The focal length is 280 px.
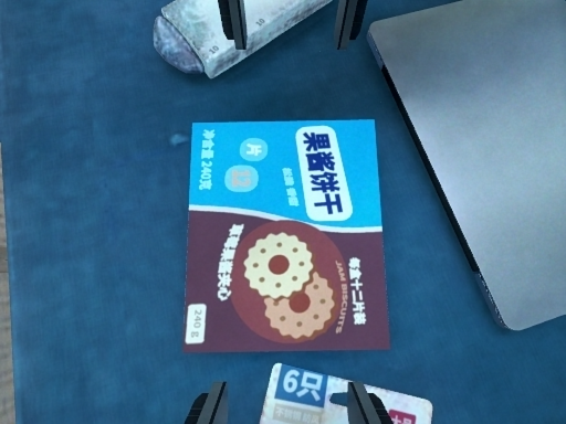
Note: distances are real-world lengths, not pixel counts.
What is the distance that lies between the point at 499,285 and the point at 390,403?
12.6 cm

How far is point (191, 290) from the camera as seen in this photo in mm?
187

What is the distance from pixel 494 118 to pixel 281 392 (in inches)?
11.80

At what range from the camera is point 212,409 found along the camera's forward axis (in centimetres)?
12.5

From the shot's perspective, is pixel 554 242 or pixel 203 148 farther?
pixel 554 242

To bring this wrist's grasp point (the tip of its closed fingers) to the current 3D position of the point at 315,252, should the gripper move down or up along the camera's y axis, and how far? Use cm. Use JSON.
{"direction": "up", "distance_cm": 6.9}

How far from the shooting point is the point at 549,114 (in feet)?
0.860

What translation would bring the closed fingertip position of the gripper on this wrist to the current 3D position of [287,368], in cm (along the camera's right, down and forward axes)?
(0.1, 2.5, 7.5)

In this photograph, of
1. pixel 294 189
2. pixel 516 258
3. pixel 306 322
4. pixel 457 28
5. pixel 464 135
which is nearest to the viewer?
pixel 306 322

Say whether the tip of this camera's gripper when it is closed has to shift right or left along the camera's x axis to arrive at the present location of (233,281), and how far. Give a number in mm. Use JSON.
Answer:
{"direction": "left", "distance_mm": 35}

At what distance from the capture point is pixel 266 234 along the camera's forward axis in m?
0.197

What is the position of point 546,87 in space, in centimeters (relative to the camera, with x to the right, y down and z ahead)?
(25.0, -11.8, 26.9)

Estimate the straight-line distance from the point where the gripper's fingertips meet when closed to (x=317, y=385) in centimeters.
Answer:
8.5

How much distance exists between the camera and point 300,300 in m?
0.187

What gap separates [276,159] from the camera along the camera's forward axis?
0.210m

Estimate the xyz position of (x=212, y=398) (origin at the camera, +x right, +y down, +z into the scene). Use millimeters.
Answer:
(-33, 86, 132)

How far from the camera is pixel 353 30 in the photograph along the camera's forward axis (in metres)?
0.185

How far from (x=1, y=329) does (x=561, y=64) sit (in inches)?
43.57

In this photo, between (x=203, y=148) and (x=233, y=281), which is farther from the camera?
(x=203, y=148)

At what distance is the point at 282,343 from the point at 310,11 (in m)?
0.318

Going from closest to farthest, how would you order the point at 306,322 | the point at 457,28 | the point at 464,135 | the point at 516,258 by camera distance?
1. the point at 306,322
2. the point at 516,258
3. the point at 464,135
4. the point at 457,28

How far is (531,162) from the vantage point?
0.820ft

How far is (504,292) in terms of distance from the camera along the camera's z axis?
0.224 metres

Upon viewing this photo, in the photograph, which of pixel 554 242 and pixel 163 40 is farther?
pixel 163 40

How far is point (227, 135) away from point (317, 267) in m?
0.118

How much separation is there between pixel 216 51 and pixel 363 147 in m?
0.164

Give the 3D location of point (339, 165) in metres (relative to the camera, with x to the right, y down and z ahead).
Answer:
(0.042, -0.035, 0.210)
